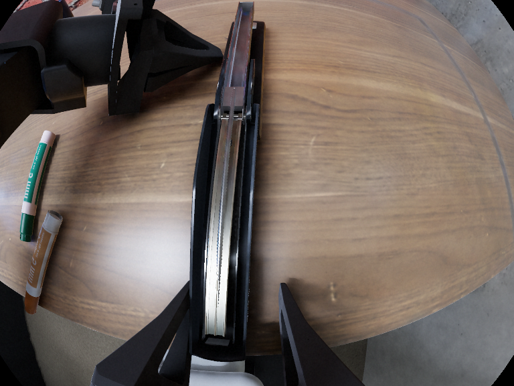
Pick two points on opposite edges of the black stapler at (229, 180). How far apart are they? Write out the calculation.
True size ≈ 3.2 cm
Endpoints: (193, 178), (254, 182)
Size in pixels = √((254 - 193)² + (182 - 178)²) = 61 px
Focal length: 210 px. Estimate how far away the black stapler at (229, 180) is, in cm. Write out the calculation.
Distance = focal length × true size / size in pixels = 210 × 3.2 / 61 = 11.0 cm
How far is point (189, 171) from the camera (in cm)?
14.2
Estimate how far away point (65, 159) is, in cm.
14.6
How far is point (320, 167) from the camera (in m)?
0.143
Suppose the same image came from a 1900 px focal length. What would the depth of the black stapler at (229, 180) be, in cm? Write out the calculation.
Distance = focal length × true size / size in pixels = 1900 × 3.2 / 61 = 99.7 cm
